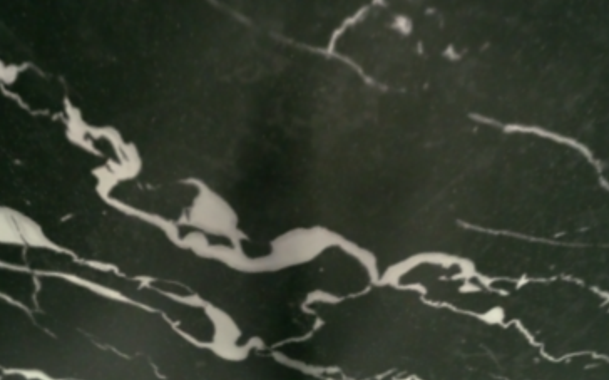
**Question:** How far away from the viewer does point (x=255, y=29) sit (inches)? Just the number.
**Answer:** 3.1

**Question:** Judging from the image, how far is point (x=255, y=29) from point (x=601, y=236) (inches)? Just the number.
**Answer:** 4.4

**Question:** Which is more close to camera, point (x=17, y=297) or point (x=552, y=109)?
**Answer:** point (x=552, y=109)

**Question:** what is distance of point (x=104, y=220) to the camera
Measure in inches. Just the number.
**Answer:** 3.8

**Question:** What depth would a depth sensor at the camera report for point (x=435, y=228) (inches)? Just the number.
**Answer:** 3.7

